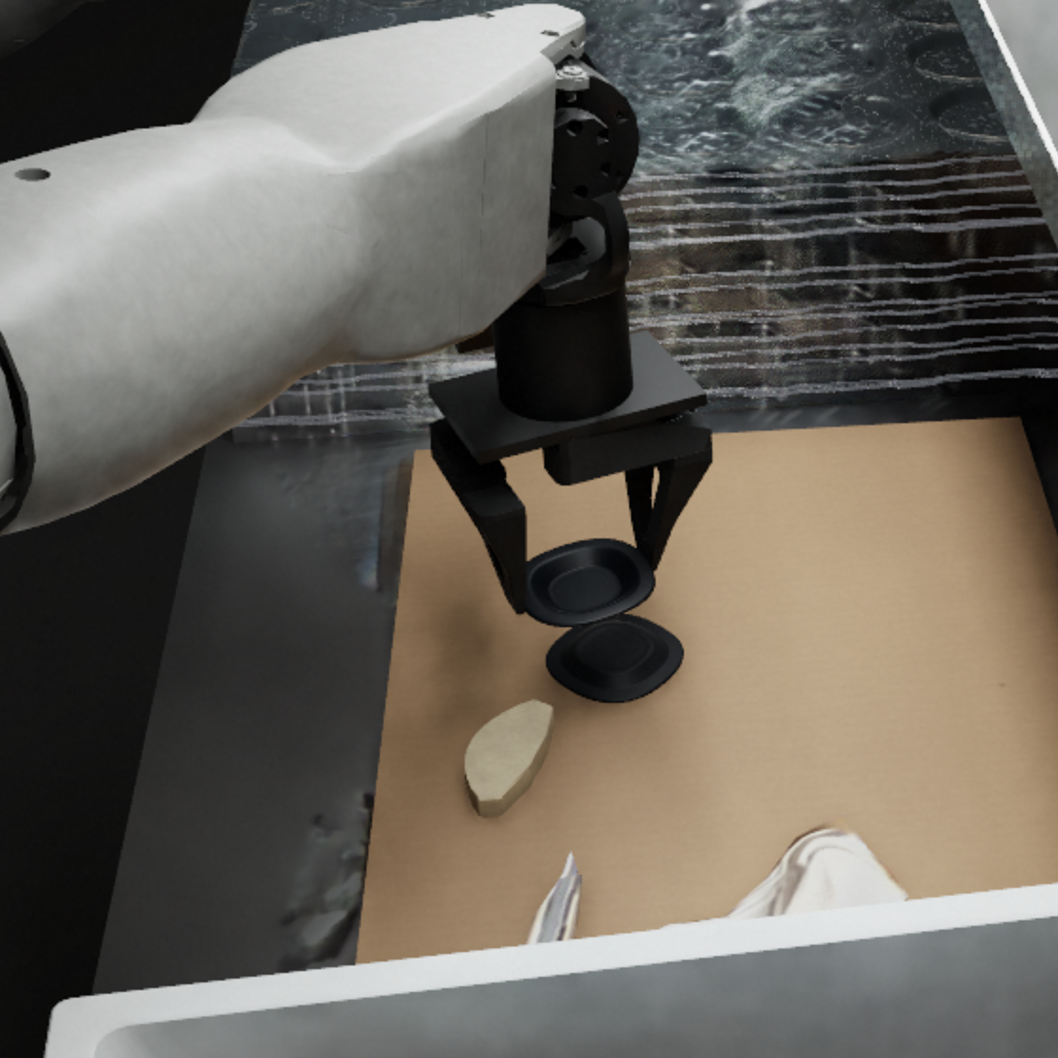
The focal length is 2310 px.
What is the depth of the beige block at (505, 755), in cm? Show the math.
True size ≈ 3.3 cm
Edge pixels: (472, 739), (538, 772)
Apparent size = sqrt((538 - 472)^2 + (772 - 739)^2) = 74 px
Distance = focal length * true size / apparent size = 2310 * 3.3 / 74 = 103.0 cm
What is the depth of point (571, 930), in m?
0.91
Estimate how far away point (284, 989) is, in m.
0.75
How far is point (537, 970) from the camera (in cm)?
75.6
